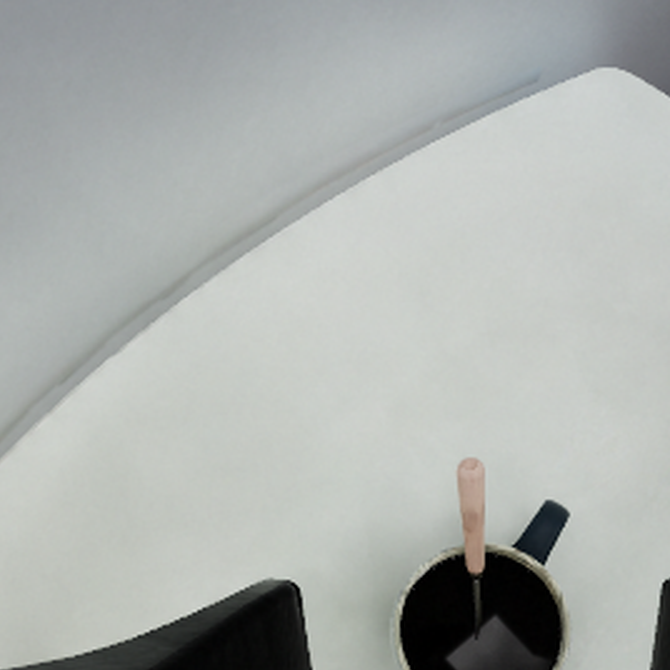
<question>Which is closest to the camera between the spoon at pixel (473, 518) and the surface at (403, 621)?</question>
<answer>Checking the spoon at pixel (473, 518) against the surface at (403, 621), the one with less depth is the spoon at pixel (473, 518).</answer>
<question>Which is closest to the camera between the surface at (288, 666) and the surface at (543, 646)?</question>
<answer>Checking the surface at (288, 666) against the surface at (543, 646), the one with less depth is the surface at (288, 666).</answer>
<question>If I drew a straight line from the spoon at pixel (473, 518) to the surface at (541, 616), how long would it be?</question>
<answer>Measured point to point, the spoon at pixel (473, 518) and the surface at (541, 616) are 8.3 cm apart.</answer>
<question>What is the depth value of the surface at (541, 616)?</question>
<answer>The camera sees the surface at (541, 616) at a depth of 23.4 cm.</answer>
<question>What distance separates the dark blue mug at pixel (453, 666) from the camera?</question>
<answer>The depth of the dark blue mug at pixel (453, 666) is 23.1 cm.</answer>
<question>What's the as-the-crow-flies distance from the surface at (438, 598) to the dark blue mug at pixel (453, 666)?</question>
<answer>Going straight from the surface at (438, 598) to the dark blue mug at pixel (453, 666) covers 3.5 cm.</answer>
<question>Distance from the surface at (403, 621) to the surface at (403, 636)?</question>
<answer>The surface at (403, 636) and the surface at (403, 621) sit about 0.8 cm from each other.</answer>
